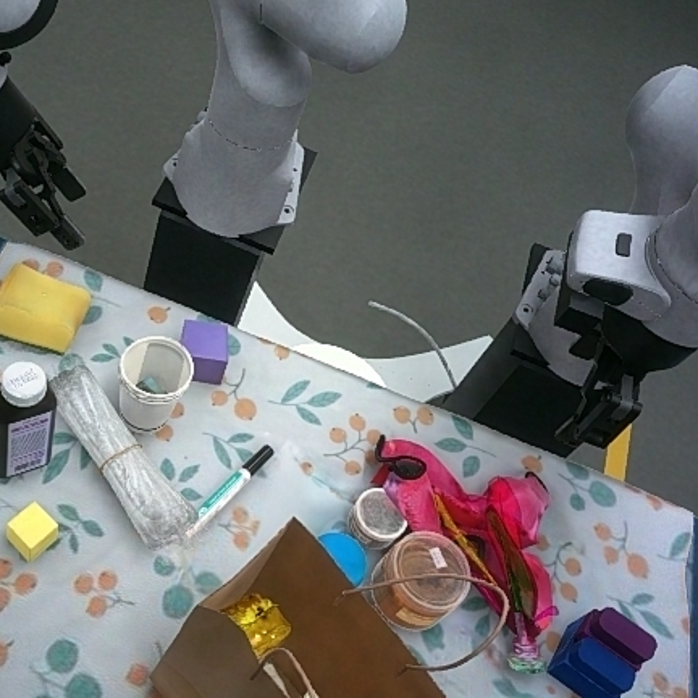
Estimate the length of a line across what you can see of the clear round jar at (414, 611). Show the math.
Real span ≈ 7.2 cm
Endpoints: (373, 600), (442, 619)
Span in the image = √((442 - 373)² + (619 - 600)²) = 72 px
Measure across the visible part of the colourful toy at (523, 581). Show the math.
Real span ≈ 19.2 cm
Endpoints: (507, 480), (539, 673)
Span in the image = √((539 - 507)² + (673 - 480)²) = 196 px
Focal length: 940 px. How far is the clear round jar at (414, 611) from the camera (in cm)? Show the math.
Distance = focal length · real span / span in the image = 940 · 7.2 / 72 = 94.0 cm
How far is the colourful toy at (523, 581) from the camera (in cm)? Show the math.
Distance = focal length · real span / span in the image = 940 · 19.2 / 196 = 92.1 cm
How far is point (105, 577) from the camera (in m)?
0.925
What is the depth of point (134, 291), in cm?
112.7
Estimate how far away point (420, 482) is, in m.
0.981
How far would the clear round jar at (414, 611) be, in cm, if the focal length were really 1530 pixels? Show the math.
Distance = focal length · real span / span in the image = 1530 · 7.2 / 72 = 153.0 cm
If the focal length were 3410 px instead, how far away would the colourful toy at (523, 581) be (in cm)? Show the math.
Distance = focal length · real span / span in the image = 3410 · 19.2 / 196 = 334.0 cm
